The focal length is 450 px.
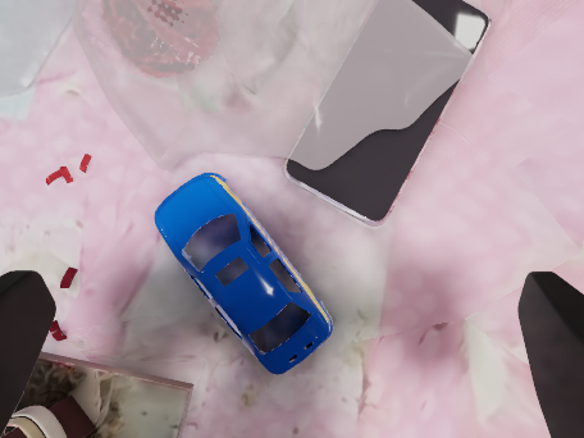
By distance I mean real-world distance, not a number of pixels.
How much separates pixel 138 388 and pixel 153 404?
1.3 cm

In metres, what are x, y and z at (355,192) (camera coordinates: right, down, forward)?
(0.041, -0.017, 0.281)

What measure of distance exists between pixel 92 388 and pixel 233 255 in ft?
0.40

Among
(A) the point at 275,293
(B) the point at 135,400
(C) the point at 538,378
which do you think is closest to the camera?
(C) the point at 538,378

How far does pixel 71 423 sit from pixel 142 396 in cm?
3.8

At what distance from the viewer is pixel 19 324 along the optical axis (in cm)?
8.2

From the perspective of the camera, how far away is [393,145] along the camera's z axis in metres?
0.28

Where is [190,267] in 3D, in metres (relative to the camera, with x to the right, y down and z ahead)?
(-0.056, 0.027, 0.268)

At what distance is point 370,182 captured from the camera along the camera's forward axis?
0.920 ft

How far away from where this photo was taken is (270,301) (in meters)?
0.26

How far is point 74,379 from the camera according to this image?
0.962ft

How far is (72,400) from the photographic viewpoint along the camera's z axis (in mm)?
290

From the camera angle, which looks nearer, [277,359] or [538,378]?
[538,378]

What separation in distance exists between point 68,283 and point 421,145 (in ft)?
0.78

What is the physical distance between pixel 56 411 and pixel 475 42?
1.094 feet

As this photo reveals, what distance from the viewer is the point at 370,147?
28.2 centimetres

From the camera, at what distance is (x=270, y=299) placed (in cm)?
25.6

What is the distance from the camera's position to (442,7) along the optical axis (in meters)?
0.28

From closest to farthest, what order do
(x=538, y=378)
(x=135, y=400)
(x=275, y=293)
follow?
(x=538, y=378), (x=275, y=293), (x=135, y=400)

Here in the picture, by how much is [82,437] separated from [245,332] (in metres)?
0.11

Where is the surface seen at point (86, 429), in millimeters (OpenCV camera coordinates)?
(-116, 122, 283)

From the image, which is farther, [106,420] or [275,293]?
[106,420]

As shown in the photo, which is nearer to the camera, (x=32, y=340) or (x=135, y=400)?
(x=32, y=340)
